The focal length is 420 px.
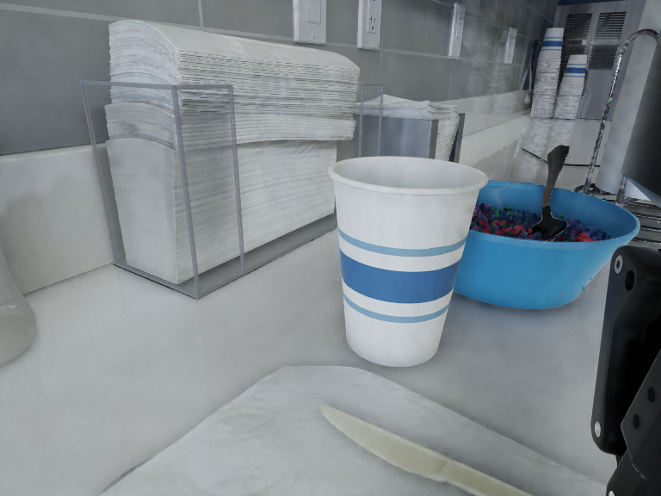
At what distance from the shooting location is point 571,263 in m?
0.286

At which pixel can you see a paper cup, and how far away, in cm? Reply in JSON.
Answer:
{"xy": [382, 286], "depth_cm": 23.1}

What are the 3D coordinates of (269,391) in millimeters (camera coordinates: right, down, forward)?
(-33, 78, 231)

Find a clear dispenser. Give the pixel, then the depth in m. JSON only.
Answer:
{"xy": [194, 189], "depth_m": 0.302}

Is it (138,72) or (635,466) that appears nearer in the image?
(635,466)

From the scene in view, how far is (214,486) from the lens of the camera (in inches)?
7.01

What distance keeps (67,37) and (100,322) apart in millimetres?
221

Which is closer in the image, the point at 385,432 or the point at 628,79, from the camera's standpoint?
the point at 385,432

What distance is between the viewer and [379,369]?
0.830 feet

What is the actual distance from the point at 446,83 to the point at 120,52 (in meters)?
0.892

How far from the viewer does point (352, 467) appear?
188 mm

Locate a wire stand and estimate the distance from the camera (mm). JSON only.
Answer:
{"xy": [595, 191], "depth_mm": 501}

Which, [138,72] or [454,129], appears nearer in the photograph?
[138,72]

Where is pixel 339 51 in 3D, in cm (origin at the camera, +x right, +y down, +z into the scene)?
(1.4, -29.4, 63.1)

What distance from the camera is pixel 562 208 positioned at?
0.400m

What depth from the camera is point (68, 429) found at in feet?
0.679

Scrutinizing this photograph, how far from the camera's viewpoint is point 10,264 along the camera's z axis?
1.025 feet

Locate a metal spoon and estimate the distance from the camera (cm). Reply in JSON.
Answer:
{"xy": [548, 223], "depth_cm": 37.4}

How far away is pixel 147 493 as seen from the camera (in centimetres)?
17.4

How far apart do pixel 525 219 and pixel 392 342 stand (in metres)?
0.230

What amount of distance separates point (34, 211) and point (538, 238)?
0.399m
